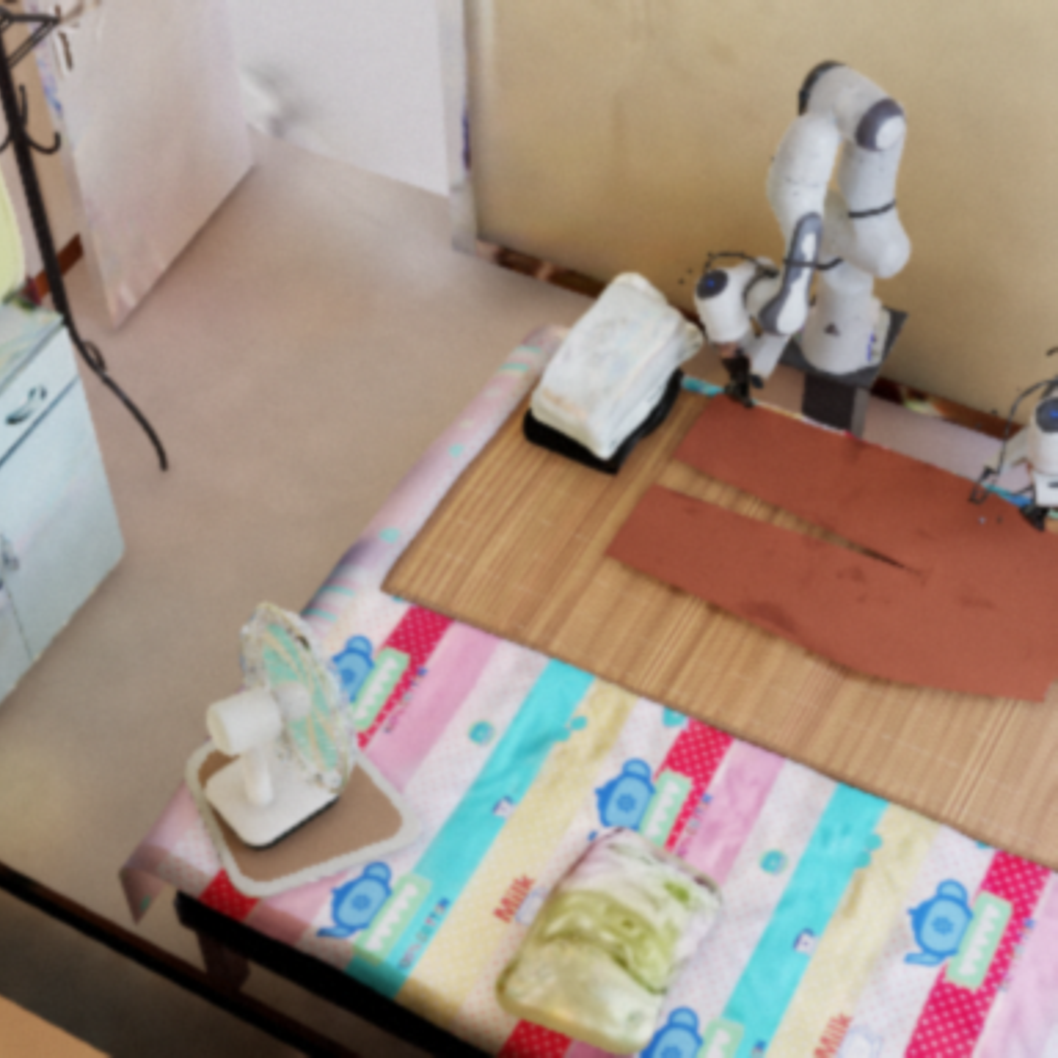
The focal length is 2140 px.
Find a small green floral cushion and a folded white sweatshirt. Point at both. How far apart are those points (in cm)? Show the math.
Small green floral cushion: at (579, 954), depth ≈ 355.1 cm
Folded white sweatshirt: at (626, 362), depth ≈ 425.8 cm
Gap across the image ≈ 105.3 cm
Depth gap = 425.8 − 355.1 = 70.7 cm
Total distance = √(gap across the image² + depth gap²) = √(105.3² + 70.7²) = 126.8 cm
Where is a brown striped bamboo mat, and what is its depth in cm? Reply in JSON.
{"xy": [604, 621], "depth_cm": 410.1}
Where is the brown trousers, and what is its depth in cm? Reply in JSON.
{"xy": [993, 629], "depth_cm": 399.3}
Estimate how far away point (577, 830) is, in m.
3.823
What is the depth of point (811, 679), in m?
3.981
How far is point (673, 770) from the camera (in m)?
3.881
